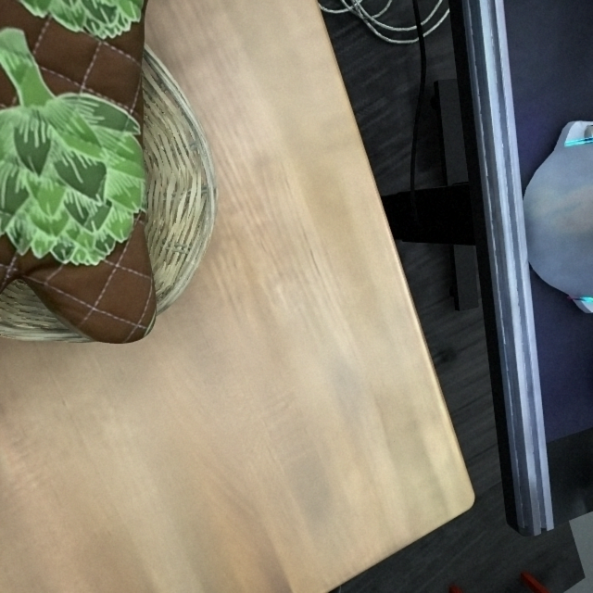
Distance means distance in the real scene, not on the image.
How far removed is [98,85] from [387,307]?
0.233 metres

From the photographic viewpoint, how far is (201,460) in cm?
36.7

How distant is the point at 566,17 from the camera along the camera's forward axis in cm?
53.7

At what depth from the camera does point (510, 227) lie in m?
0.526

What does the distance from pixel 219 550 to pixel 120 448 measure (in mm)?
99

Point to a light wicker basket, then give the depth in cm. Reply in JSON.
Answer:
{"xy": [207, 218], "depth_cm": 29.7}

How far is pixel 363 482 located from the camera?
16.03 inches

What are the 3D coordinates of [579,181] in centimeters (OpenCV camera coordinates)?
(24.4, -9.9, 48.9)

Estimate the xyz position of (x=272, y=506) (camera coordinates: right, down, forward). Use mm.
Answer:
(-16, 143, 387)

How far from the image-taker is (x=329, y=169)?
0.372 m

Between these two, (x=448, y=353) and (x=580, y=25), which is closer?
(x=580, y=25)

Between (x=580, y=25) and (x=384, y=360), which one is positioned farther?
(x=580, y=25)

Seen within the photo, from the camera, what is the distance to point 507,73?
0.499 m

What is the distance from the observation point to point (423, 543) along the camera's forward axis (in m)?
1.638

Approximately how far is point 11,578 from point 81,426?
0.324 feet

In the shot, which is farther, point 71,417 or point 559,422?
point 559,422

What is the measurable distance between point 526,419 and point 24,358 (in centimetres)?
44.4

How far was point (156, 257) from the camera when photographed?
31.0cm
